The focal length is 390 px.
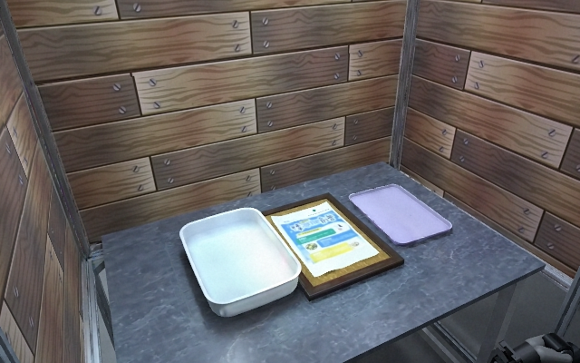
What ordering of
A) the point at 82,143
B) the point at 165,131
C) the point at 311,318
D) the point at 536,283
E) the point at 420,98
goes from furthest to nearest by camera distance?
the point at 536,283
the point at 420,98
the point at 165,131
the point at 82,143
the point at 311,318

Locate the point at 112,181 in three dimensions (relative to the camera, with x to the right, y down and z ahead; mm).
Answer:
(-532, -1, 1178)

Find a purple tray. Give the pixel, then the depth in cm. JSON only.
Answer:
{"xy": [402, 227], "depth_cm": 123.7}

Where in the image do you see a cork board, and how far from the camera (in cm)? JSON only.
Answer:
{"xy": [358, 269], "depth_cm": 106.1}

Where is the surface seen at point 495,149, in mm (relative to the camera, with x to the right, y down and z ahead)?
(638, -100, 1219)

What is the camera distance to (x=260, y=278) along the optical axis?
1049mm

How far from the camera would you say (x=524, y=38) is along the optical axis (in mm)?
1054

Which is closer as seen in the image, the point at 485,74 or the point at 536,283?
the point at 485,74

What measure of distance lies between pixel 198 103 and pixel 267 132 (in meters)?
0.262

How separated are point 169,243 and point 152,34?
602mm

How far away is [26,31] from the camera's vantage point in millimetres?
925

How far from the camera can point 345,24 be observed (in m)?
1.295

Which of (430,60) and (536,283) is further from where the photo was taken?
(536,283)

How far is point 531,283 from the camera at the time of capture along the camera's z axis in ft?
6.707

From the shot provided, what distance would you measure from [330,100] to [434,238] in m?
0.586

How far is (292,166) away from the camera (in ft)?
4.763

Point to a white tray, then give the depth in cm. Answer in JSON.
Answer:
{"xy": [259, 259], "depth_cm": 111.2}

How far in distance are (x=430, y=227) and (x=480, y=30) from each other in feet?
1.999

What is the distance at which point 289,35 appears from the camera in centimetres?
122.5

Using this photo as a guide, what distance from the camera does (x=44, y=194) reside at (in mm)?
940
